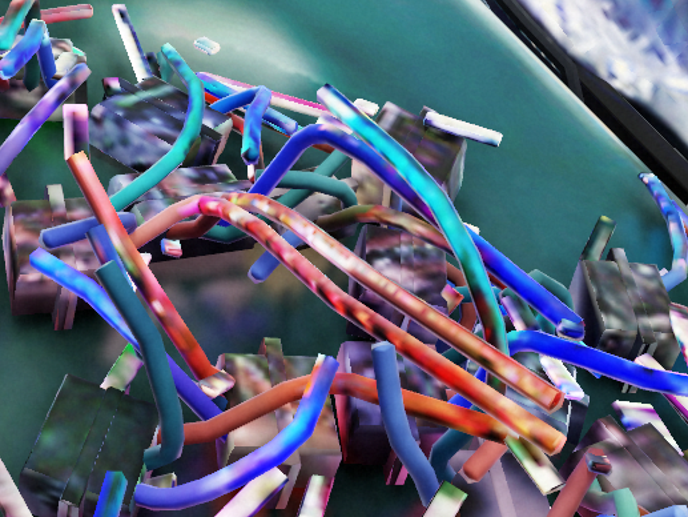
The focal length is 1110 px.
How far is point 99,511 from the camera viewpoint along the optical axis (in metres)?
0.150

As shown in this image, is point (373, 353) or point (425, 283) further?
point (425, 283)

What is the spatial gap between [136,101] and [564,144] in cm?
11.3

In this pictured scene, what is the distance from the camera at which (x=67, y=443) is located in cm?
16.8

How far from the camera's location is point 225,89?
0.255 m

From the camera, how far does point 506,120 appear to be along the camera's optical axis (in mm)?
292

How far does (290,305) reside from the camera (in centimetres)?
22.1

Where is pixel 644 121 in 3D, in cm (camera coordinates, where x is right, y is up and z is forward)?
(11.4, 5.2, 42.8)

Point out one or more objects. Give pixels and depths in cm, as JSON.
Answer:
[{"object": "wired connector", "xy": [623, 327], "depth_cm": 21.5}]

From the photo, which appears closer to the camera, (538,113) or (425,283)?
(425,283)

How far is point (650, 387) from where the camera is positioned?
0.167 m

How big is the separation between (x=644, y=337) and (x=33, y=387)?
0.371 ft

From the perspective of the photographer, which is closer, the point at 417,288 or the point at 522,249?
the point at 417,288

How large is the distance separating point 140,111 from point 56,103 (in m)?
0.031

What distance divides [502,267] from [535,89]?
152 mm

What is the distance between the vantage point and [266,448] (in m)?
0.158

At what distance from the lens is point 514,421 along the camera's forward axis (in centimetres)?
15.1

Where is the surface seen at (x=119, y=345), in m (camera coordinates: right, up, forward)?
(-0.041, -0.016, 0.203)
